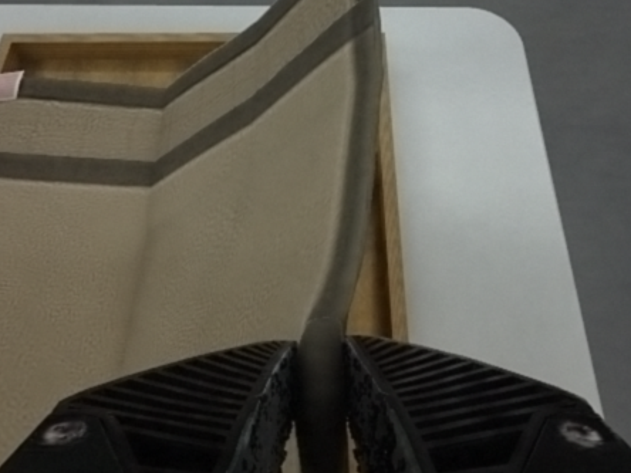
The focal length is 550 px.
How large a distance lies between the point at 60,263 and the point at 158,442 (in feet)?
0.819

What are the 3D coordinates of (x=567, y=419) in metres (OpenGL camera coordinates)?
(0.032, -0.023, -0.072)

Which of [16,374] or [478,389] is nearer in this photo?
[478,389]

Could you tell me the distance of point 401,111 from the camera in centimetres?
36.8

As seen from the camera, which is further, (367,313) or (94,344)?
(367,313)

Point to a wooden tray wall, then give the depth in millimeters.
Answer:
[199, 43], 365 millimeters

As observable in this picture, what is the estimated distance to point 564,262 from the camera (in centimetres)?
32.1

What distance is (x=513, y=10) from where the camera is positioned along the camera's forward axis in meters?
1.494

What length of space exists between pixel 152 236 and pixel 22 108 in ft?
0.397

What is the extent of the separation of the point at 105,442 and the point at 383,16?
39.6cm

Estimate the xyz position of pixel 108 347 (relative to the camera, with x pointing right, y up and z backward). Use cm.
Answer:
(-10.0, -5.3, -27.3)

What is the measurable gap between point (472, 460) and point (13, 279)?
0.276 metres

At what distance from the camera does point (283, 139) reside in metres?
0.228

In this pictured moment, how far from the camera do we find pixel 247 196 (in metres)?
0.233

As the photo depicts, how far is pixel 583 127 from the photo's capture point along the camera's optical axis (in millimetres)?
1319

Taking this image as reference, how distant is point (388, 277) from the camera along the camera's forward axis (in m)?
0.292

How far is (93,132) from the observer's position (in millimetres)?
325

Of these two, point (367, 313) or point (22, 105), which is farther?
point (22, 105)
